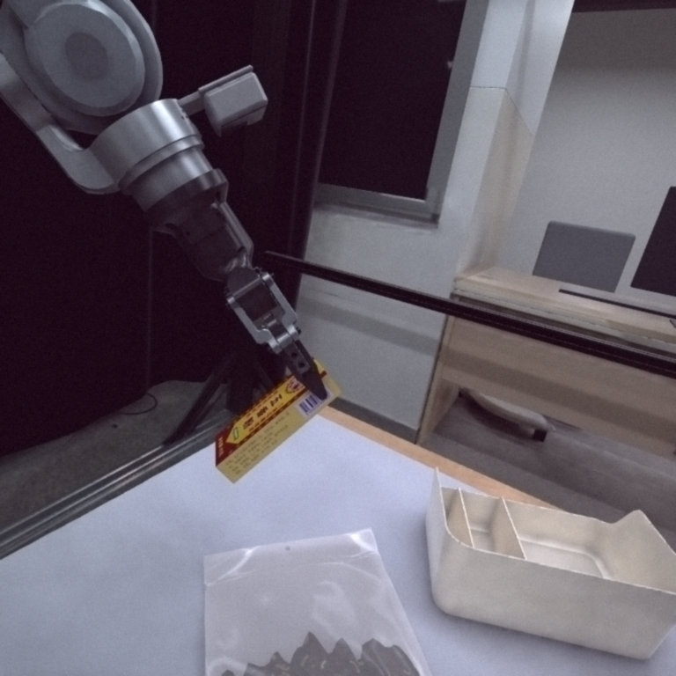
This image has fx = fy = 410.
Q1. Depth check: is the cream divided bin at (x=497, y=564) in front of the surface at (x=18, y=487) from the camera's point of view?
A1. yes

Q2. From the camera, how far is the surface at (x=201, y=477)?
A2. 0.53 m

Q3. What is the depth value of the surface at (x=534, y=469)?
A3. 1.76 m

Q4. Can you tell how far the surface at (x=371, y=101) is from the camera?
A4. 1.53 m

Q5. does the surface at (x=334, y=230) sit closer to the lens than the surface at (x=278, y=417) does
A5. no

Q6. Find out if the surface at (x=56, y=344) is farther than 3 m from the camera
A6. no

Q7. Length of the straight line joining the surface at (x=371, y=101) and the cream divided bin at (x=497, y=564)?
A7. 1.58 m

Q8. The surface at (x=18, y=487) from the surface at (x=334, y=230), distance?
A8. 1.39 m

